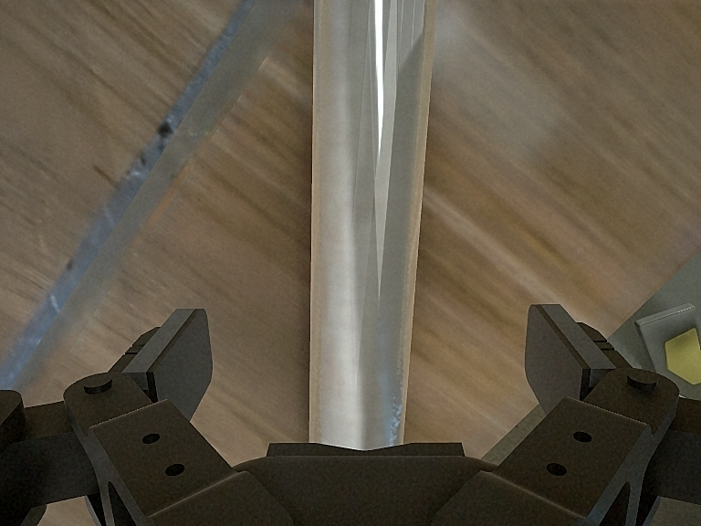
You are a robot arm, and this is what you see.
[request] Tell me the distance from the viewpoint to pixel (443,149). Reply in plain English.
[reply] That's 0.241 m.
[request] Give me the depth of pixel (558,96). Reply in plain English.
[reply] Estimated at 0.233 m.
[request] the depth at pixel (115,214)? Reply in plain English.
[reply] About 0.252 m from the camera.
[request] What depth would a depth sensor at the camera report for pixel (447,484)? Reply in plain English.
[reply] Roughly 0.077 m from the viewpoint.
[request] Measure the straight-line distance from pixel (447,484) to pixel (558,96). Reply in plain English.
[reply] Approximately 0.200 m.
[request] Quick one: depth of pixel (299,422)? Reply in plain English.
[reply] Roughly 0.286 m.
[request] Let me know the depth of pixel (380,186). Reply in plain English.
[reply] I'd estimate 0.201 m.
